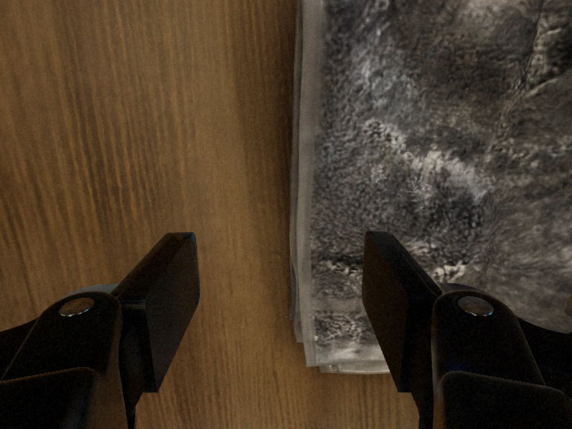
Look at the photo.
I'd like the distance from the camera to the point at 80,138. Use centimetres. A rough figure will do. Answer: 17 centimetres
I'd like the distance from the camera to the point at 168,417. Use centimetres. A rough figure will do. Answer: 21 centimetres
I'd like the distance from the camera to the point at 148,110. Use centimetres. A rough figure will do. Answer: 16 centimetres
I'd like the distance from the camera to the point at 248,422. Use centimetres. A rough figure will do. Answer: 21 centimetres
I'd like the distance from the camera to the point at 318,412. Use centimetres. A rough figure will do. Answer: 21 centimetres
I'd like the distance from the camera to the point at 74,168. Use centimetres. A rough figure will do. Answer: 17 centimetres
